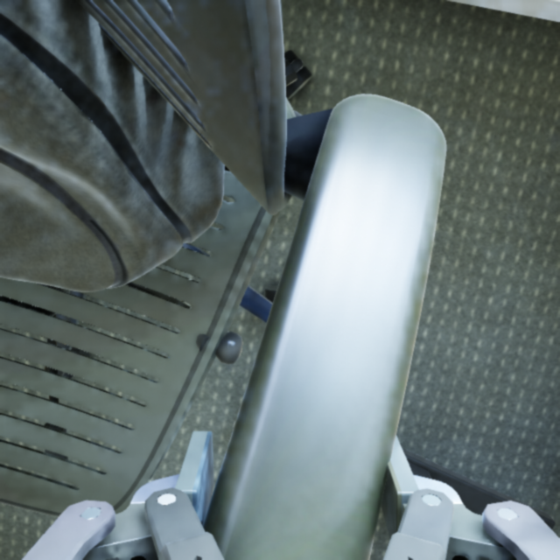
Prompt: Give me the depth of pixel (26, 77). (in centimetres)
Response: 21.8

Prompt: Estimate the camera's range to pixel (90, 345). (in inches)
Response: 19.9

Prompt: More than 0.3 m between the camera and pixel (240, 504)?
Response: no

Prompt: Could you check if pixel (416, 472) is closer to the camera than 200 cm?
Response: yes

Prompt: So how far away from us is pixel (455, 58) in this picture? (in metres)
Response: 0.871

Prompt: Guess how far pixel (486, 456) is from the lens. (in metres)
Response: 1.014

